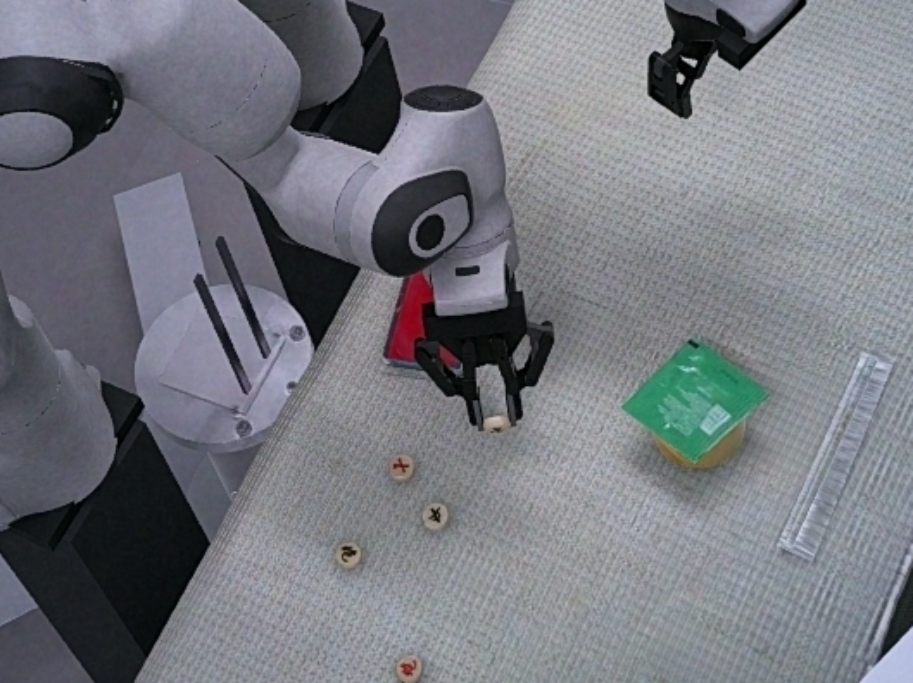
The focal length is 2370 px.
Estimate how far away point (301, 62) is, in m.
2.414
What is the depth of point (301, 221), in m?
2.039
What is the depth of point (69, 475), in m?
2.240
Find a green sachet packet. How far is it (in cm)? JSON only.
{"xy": [696, 387], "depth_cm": 219.1}
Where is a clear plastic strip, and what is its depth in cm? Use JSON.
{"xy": [829, 471], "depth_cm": 218.8}
